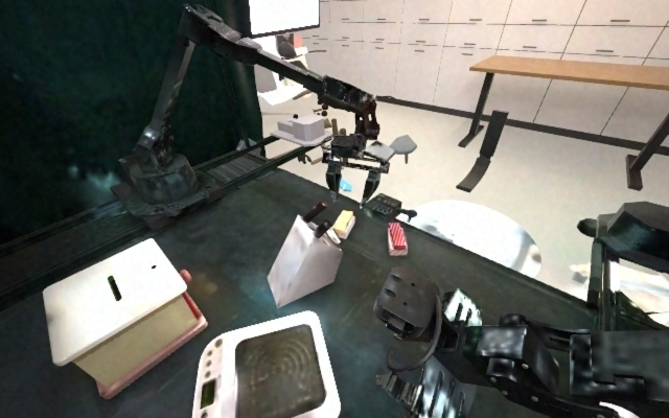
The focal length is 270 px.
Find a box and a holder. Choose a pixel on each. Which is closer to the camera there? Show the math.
Box: at (134, 294), depth ≈ 37.6 cm
Holder: at (299, 261), depth ≈ 45.0 cm
Depths: 37.6 < 45.0
Closer: box
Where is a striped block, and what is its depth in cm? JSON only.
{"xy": [399, 239], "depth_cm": 56.5}
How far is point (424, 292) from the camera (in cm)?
23.7
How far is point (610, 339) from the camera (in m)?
0.175
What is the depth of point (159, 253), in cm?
43.8
